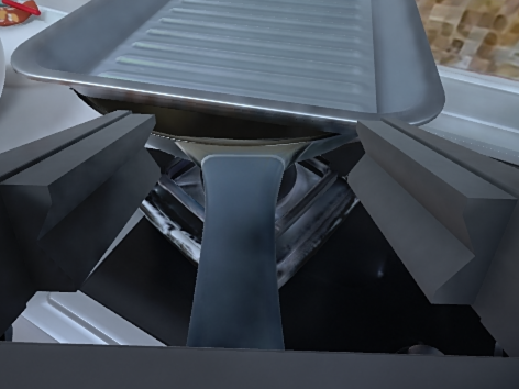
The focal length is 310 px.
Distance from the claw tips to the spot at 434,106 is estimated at 12.8 centimetres.
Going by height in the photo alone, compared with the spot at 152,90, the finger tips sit lower.
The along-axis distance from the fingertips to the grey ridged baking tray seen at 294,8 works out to 30.4 centimetres.
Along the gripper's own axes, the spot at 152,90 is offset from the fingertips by 6.2 centimetres left, 0.7 centimetres up and 8.9 centimetres forward.
